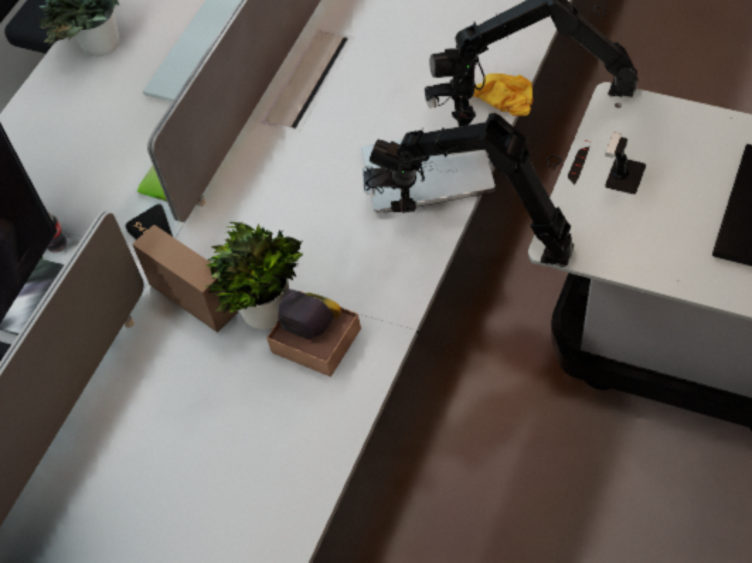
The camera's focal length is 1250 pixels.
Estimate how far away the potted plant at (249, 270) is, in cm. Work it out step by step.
Real span ≈ 18.6 cm
Opposite edges: (215, 256), (288, 286)
Apparent span = √((288 - 215)² + (286 - 256)²) = 79 px
Depth = focal length × real span / apparent span = 1250 × 18.6 / 79 = 294.3 cm
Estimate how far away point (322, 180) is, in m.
3.322
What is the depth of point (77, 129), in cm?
347.6
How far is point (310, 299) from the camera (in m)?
2.936
